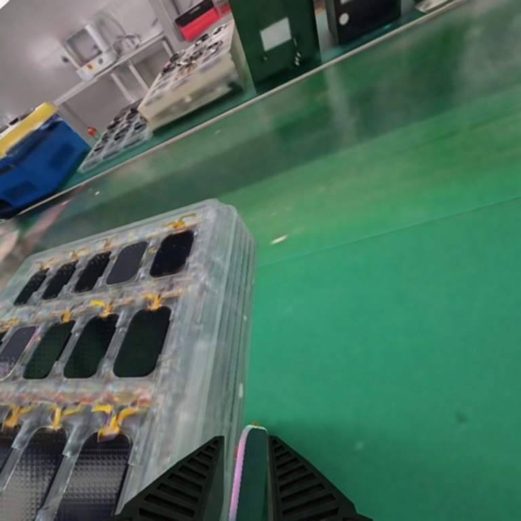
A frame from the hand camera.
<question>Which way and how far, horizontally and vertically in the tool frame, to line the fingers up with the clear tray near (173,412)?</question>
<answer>left 3.6cm and up 2.0cm</answer>
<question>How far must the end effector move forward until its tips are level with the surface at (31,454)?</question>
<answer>3.5cm</answer>
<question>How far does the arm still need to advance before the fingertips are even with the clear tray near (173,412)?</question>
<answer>0.8cm</answer>
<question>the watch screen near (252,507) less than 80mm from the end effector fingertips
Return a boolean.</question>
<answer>true</answer>
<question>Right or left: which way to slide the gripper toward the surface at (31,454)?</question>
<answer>left</answer>
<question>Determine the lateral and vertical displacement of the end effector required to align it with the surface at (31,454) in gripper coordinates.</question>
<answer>left 12.6cm and down 1.5cm</answer>
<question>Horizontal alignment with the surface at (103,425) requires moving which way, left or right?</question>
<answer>left</answer>
